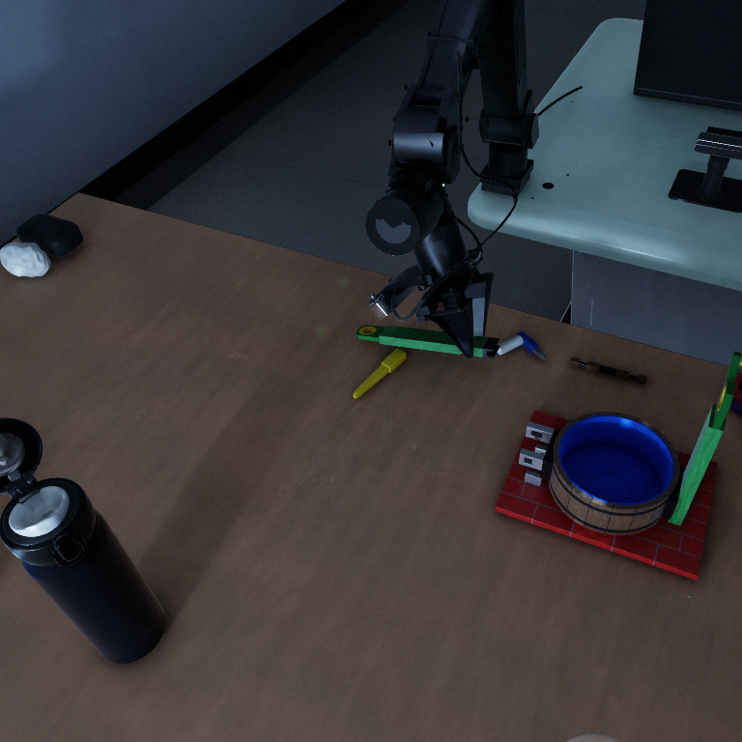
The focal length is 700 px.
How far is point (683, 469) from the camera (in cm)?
67.7
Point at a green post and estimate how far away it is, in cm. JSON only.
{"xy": [420, 337], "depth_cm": 85.4}
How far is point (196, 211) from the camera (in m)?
2.55
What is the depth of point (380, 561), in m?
0.69
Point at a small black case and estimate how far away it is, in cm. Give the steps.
Position in the image: (43, 233)
Opposite edges: (24, 221), (77, 246)
Apparent span = sqrt((77 - 24)^2 + (246 - 221)^2) = 59 px
Real span: about 9.6 cm
Distance = focal length * real span / apparent span = 700 * 9.6 / 59 = 113.9 cm
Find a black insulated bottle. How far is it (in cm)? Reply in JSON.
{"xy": [117, 603], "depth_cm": 58.0}
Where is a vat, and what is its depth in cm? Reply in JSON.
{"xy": [585, 488], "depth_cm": 72.1}
